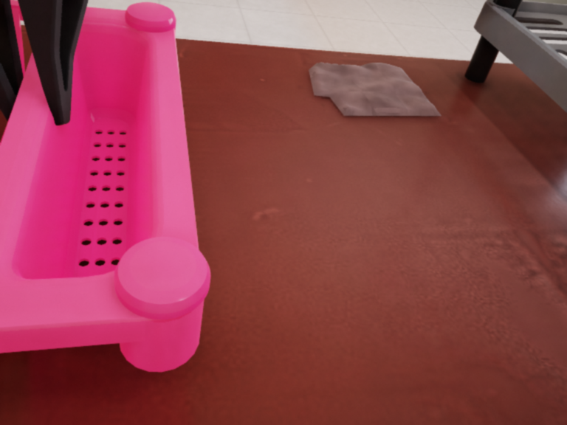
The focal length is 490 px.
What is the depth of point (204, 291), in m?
0.151
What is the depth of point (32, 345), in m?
0.143
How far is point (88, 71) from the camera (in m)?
0.295
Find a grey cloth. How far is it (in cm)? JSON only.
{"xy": [376, 80], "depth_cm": 43.1}
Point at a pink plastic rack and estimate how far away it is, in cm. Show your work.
Pixel: (143, 285)
Endpoints: (113, 278), (210, 278)
Span in pixels = 210 - 113 = 97 px
Real span: about 2.9 cm
Distance = focal length * real span / span in pixels = 490 * 2.9 / 97 = 14.6 cm
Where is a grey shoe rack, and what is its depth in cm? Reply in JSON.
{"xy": [500, 19], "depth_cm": 41.8}
